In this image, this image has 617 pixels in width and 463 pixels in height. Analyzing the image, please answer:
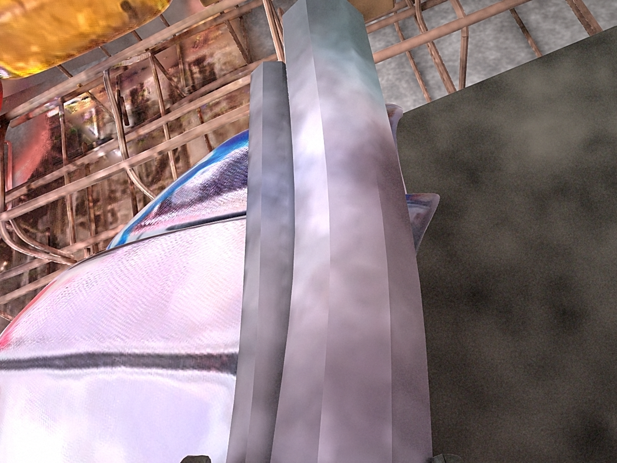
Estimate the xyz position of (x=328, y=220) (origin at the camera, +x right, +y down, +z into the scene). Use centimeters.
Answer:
(0.5, -0.3, 11.4)

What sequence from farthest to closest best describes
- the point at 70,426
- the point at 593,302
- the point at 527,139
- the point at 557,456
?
the point at 527,139
the point at 593,302
the point at 557,456
the point at 70,426

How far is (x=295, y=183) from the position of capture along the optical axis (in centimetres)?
13.1

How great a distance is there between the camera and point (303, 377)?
0.313 ft

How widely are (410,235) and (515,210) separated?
0.720ft

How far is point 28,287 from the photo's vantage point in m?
0.505

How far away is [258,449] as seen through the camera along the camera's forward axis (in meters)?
0.097

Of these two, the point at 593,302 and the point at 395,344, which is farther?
the point at 593,302

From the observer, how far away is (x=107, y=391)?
0.186 metres

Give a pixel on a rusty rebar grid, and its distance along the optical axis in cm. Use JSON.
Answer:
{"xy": [111, 143], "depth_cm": 52.9}

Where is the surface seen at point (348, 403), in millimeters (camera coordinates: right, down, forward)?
(7, 32, 88)

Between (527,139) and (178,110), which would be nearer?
(527,139)

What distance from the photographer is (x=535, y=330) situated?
11.06 inches

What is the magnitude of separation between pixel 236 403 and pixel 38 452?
0.424 ft

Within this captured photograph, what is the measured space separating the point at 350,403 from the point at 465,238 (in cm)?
24.6

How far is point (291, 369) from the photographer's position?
3.90 inches

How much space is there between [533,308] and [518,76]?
0.570 feet

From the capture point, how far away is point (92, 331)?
20.1cm
